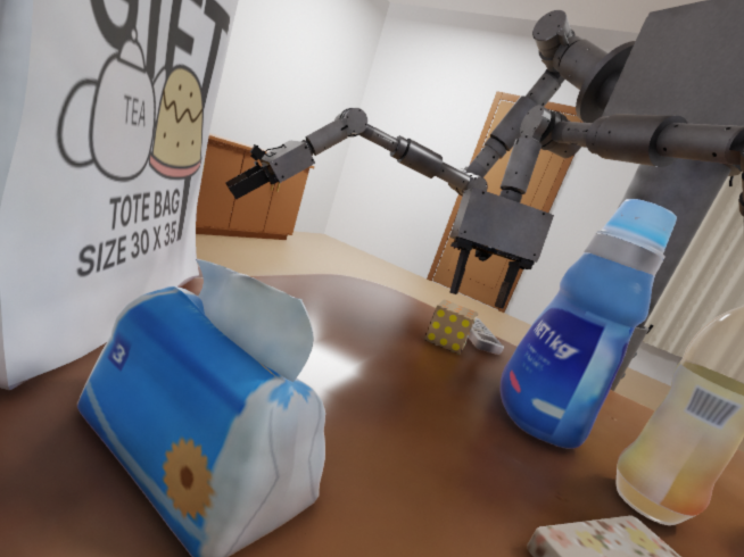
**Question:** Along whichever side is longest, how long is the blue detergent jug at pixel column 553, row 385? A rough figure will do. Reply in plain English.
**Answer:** around 0.20 m

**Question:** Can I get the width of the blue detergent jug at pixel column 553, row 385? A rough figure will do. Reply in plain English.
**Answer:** Looks like 0.09 m.

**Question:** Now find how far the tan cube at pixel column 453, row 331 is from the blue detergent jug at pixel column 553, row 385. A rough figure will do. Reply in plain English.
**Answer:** 0.20 m

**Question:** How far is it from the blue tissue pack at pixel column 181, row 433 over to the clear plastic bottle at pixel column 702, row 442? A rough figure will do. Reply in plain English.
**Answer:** Just about 0.37 m.

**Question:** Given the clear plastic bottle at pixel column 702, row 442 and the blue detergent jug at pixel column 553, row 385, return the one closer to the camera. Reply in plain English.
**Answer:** The closer one is the clear plastic bottle.

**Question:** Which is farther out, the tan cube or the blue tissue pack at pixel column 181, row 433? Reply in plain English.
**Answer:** That would be the tan cube.

